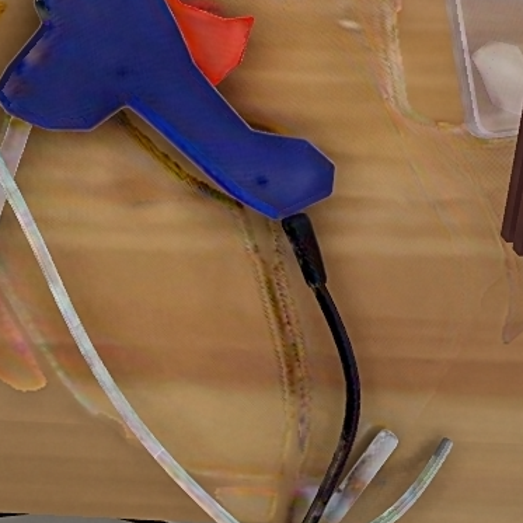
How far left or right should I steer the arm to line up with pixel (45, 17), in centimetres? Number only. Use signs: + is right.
-4.9
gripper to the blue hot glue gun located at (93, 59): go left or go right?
left
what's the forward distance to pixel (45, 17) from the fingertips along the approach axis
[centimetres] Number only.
11.5
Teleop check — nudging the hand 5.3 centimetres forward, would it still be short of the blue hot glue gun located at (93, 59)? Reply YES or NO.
YES.
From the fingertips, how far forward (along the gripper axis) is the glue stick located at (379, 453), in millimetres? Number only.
88
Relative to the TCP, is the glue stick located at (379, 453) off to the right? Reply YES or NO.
YES.
